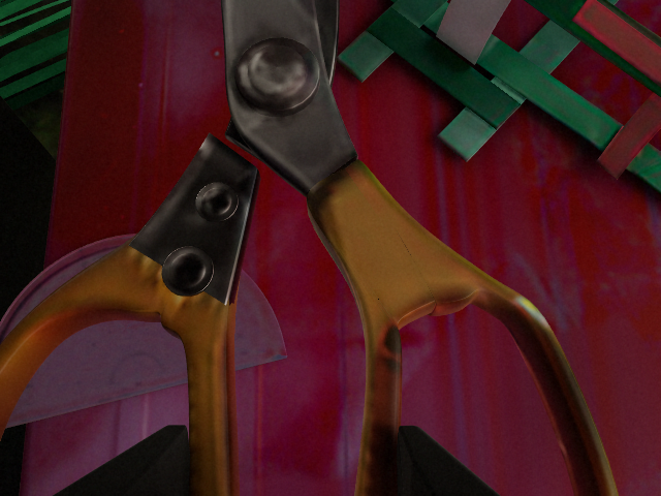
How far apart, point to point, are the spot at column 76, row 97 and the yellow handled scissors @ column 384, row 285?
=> 21.4 centimetres.
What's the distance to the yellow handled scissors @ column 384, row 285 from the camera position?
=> 10.8 centimetres.
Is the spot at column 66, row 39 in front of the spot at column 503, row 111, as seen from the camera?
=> No.
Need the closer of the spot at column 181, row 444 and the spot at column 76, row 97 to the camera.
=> The spot at column 181, row 444.
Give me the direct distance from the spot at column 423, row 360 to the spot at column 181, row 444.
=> 16.2 centimetres.
